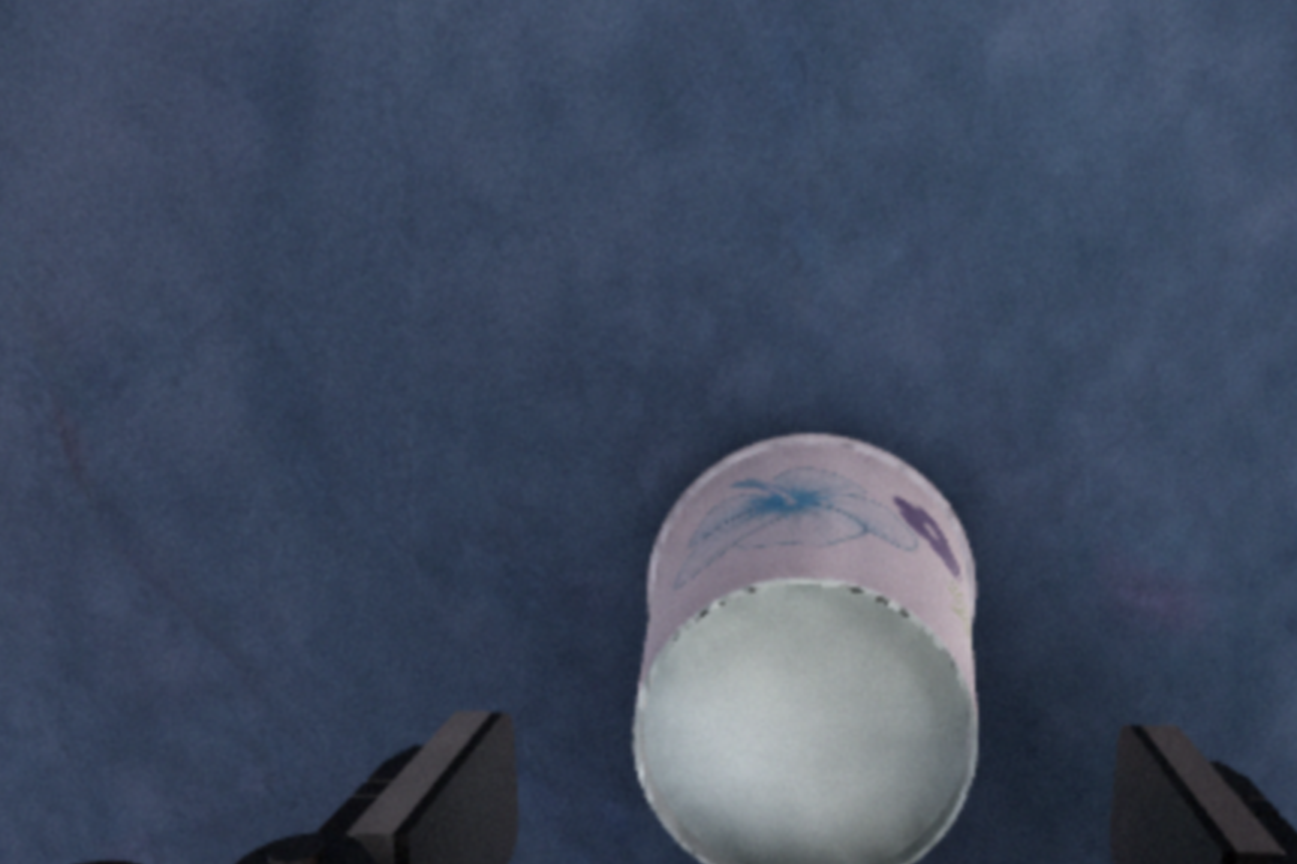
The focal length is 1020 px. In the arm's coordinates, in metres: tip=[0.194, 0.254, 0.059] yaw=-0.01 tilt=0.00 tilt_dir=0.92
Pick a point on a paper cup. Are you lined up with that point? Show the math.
Paper cup: pixel (865, 573)
Spot straight below the gripper: (813, 741)
Gap right in the image ≈ 0.008 m
Gap up in the image ≈ 0.026 m
Image right, in the arm's axes = (cos(yaw), sin(yaw)) = (cos(-0.01), sin(-0.01)) = (1.000, -0.010)
Image up, in the arm's axes = (-sin(yaw), cos(yaw)) = (0.010, 1.000)
Move = gap right · image right + gap up · image up = 0.008 · (1.000, -0.010) + 0.026 · (0.010, 1.000) = (0.008, 0.026) m
New position = tip + move = (0.194, 0.254) + (0.008, 0.026) = (0.202, 0.280) m
Length of the move = √(0.008² + 0.026²) = 0.027 m
Lined up (within 0.02 m)? 0.027 ≥ 0.02, so no
